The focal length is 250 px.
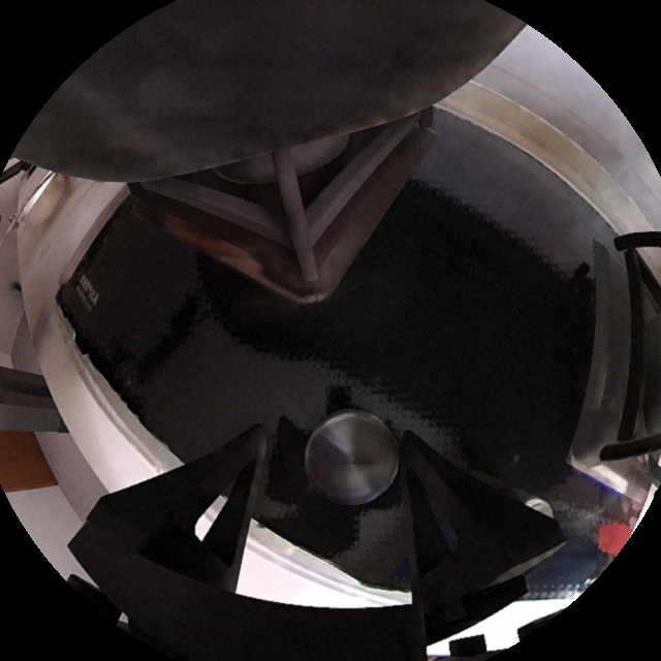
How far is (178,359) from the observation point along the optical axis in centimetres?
13.3

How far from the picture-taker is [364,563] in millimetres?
99

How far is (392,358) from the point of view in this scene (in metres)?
0.129

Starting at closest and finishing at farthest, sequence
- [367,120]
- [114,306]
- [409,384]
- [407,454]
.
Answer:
[367,120]
[407,454]
[409,384]
[114,306]

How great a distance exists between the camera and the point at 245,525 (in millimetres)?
73

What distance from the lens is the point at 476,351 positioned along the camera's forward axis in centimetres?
12.7

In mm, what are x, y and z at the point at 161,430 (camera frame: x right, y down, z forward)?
(-105, 62, 123)

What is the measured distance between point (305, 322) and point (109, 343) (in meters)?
0.154

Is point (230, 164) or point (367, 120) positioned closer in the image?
point (367, 120)

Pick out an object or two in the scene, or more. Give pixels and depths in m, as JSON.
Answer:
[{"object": "stove knob", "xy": [356, 468], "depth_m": 0.081}]

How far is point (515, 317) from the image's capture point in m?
0.131

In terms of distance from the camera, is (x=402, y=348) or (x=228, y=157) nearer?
(x=228, y=157)

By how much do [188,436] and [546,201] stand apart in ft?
1.155

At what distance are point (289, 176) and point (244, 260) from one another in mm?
71

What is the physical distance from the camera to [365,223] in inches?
5.75

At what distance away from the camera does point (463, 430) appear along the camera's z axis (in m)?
0.117

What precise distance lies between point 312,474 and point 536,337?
0.158 meters

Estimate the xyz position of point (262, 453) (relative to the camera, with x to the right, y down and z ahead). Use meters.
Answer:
(-0.030, 0.055, 0.099)
